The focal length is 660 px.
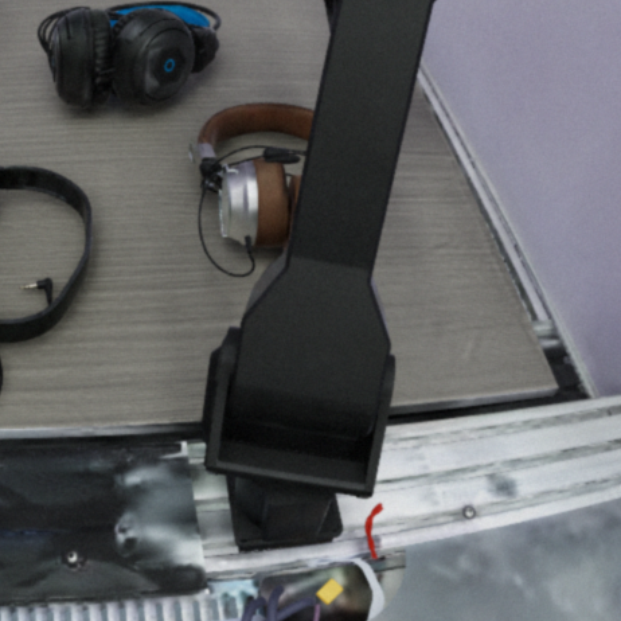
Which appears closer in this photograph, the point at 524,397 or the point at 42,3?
the point at 524,397

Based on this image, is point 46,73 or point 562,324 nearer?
point 562,324

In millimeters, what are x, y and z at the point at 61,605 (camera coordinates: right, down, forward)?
(-149, 172, 341)

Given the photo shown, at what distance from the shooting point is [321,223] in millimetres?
279

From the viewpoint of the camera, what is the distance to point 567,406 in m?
0.487

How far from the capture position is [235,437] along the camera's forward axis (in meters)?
0.338

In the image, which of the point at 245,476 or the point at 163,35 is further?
the point at 163,35

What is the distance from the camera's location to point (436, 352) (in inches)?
19.95

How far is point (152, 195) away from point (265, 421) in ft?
1.080

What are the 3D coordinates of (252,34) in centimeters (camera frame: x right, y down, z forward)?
(-8.1, -35.4, 79.4)

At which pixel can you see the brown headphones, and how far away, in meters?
(242, 210), 0.501 meters

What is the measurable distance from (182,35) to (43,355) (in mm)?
350

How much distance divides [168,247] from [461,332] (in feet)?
0.824

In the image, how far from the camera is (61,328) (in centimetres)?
47.0

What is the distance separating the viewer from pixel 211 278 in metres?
0.522

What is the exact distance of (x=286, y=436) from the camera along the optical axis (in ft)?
1.126

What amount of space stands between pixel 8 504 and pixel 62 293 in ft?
0.519

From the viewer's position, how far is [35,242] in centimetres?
51.9
